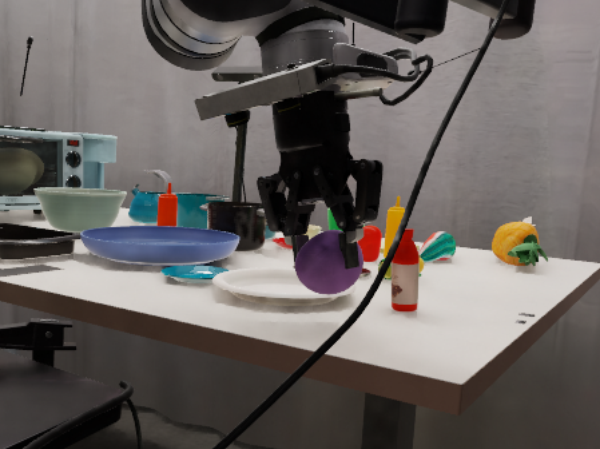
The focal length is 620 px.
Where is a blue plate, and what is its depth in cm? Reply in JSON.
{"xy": [173, 249], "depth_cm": 89.7}
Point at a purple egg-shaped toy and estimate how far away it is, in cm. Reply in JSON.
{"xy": [313, 261], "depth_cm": 60.3}
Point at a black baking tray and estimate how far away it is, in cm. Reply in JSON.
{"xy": [63, 243], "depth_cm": 97.0}
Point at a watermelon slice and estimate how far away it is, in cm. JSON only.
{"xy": [433, 250], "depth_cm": 112.2}
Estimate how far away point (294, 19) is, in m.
0.574
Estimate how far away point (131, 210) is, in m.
1.533
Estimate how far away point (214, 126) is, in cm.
201.3
